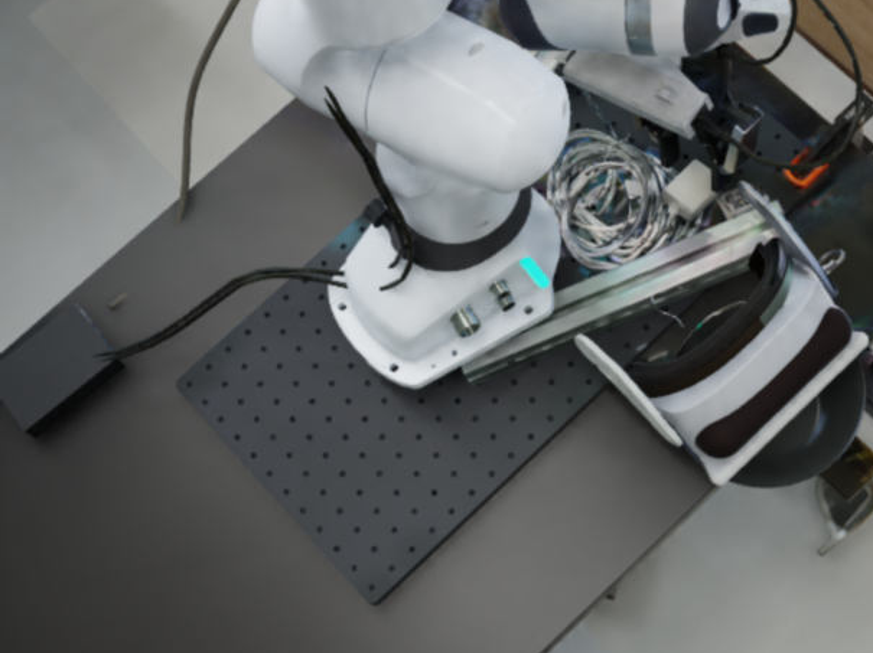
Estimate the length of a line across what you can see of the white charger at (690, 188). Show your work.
Real span ≈ 4.0 cm
Edges: (677, 175), (707, 206)
Apparent span = √((707 - 677)² + (206 - 175)²) = 43 px
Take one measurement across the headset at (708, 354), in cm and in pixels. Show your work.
Real span ≈ 20.5 cm
Edges: (644, 416), (813, 255)
Apparent span = √((813 - 644)² + (416 - 255)²) = 233 px
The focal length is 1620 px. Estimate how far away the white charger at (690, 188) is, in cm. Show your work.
Distance from the camera = focal length × real span / apparent span = 1620 × 4.0 / 43 = 150.7 cm
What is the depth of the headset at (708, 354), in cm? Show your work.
Distance from the camera = focal length × real span / apparent span = 1620 × 20.5 / 233 = 142.5 cm
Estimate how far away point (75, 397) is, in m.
1.57
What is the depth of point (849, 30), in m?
1.70
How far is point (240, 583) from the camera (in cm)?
151.5
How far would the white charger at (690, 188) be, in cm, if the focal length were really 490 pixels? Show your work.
Distance from the camera = focal length × real span / apparent span = 490 × 4.0 / 43 = 45.6 cm
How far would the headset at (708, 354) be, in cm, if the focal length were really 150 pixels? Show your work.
Distance from the camera = focal length × real span / apparent span = 150 × 20.5 / 233 = 13.2 cm
